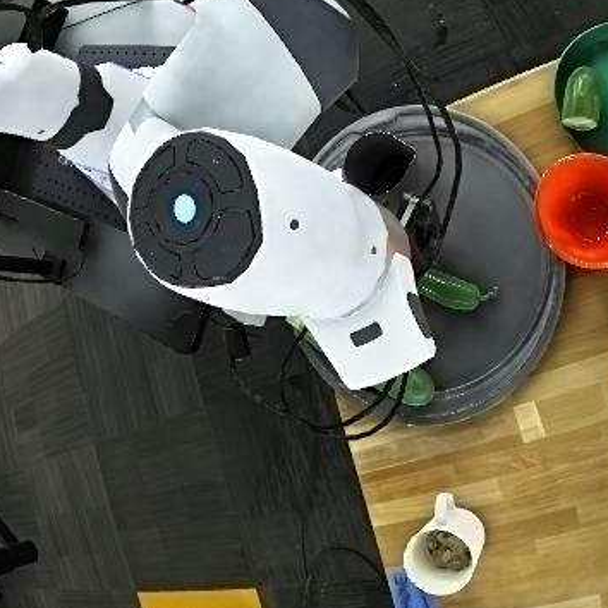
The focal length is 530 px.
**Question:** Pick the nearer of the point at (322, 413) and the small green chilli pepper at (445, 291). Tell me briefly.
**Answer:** The small green chilli pepper at (445, 291), it seems.

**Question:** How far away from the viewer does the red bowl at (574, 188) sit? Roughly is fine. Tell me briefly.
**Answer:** Around 19 inches.

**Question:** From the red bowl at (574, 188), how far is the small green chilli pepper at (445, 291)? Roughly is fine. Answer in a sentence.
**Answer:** That's roughly 7 inches.

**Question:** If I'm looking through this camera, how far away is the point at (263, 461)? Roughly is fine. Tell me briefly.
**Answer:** Maybe 61 inches.

